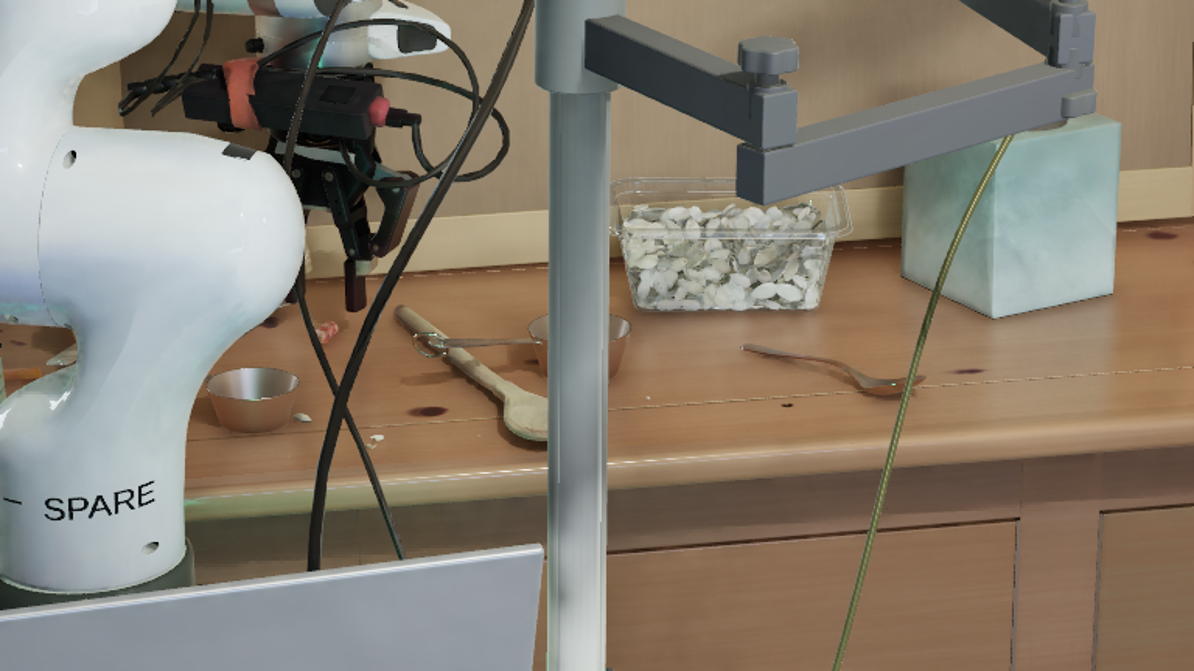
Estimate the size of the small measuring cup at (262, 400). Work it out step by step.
True size ≈ 5.4 cm
Edges: (211, 400), (293, 400)
Size in the image = 293 − 211 = 82 px
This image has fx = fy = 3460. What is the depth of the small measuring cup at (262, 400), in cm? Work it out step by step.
Distance from the camera = focal length × true size ÷ size in the image = 3460 × 5.4 ÷ 82 = 227.9 cm
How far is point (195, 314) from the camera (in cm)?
184.2
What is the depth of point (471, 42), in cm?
255.3
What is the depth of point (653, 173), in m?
2.605
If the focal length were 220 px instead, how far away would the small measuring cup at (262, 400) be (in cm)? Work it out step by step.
Distance from the camera = focal length × true size ÷ size in the image = 220 × 5.4 ÷ 82 = 14.5 cm
